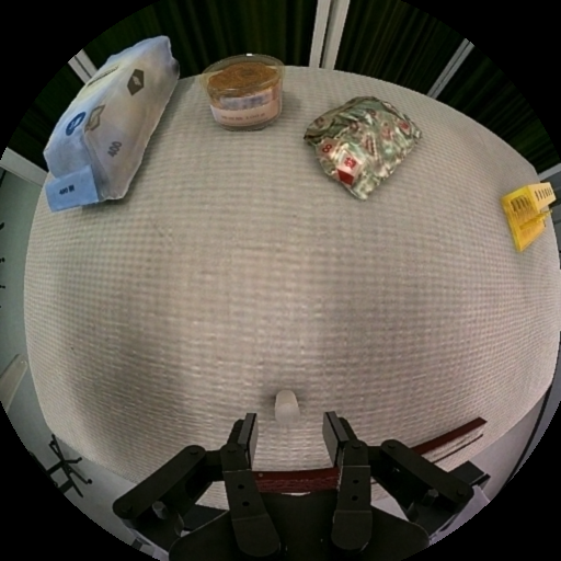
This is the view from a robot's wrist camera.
### Find which of the white cylinder at x=286, y=400 and the yellow test tube rack at x=510, y=218 lies farther from the camera.
the yellow test tube rack

### What is the distance between the camera and the clear jar at x=226, y=110? Answer in cm.
14.8 cm

### What's the straight distance from the packet at x=344, y=147 over to the white cylinder at x=286, y=400? Answer in cm.
21.8 cm

### Distance from the light blue tissue pack at x=95, y=152 to the yellow test tube rack at x=510, y=218? Answer in cm.
53.3 cm

### Need the camera-distance difference: the spot at x=477, y=357 minus the spot at x=107, y=152. Answer in cm.
4.1 cm

### So how far is the clear jar at x=226, y=110 from the spot at x=238, y=378? Answer in cm.
24.5 cm

### need distance the spot at x=361, y=365 to the spot at x=477, y=357
Answer in cm.
17.3 cm

